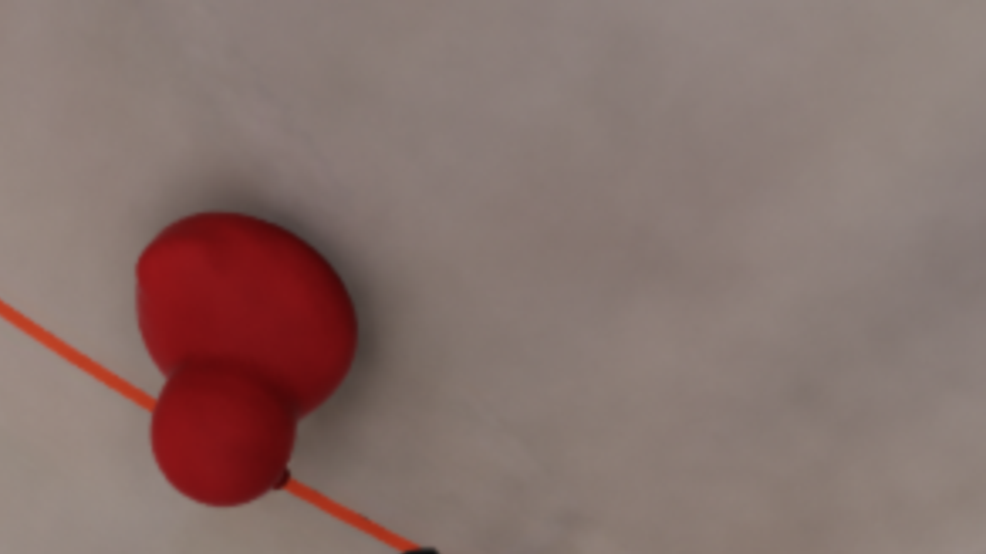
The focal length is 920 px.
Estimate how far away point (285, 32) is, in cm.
14.4
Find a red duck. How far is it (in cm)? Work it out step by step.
Location: (241, 319)
Edges: (246, 212), (246, 502)
Size in pixels = 502 - 212 = 290 px
Real size ≈ 5.2 cm
Depth = focal length · real size / size in pixels = 920 · 5.2 / 290 = 16.5 cm
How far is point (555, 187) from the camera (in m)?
0.16
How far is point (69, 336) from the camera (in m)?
0.19
